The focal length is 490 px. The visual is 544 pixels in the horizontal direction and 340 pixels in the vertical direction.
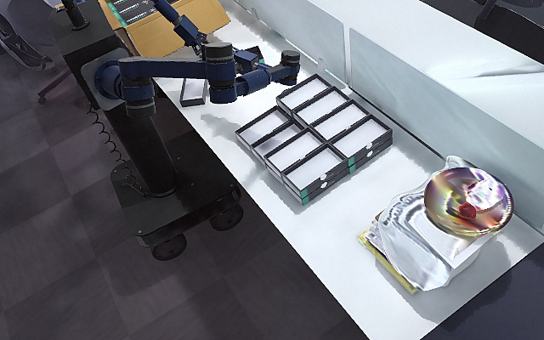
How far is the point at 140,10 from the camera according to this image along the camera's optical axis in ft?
7.91

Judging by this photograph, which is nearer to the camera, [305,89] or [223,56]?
[223,56]

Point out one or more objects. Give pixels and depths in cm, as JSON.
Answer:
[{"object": "crumpled shiny sheet", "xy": [446, 256], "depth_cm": 127.5}, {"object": "open box", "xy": [254, 127], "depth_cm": 191.4}]

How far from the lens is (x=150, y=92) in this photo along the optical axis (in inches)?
57.04

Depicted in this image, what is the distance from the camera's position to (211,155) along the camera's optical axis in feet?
7.86

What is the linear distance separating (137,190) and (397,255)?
137.0cm

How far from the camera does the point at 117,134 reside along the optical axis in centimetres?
200.6

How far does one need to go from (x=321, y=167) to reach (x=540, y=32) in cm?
128.2

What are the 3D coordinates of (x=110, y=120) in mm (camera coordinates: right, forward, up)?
(-637, 1939, 195)

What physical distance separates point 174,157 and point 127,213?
0.36m

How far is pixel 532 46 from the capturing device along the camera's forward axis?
2.25 meters

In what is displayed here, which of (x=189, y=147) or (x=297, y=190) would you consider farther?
(x=189, y=147)

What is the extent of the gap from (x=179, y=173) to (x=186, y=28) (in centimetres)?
73.6

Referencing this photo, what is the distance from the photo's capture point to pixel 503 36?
92.10 inches

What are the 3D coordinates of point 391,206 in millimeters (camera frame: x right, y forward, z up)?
(341, 1410, -106)

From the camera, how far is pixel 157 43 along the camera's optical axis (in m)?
2.18

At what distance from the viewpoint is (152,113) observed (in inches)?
58.07
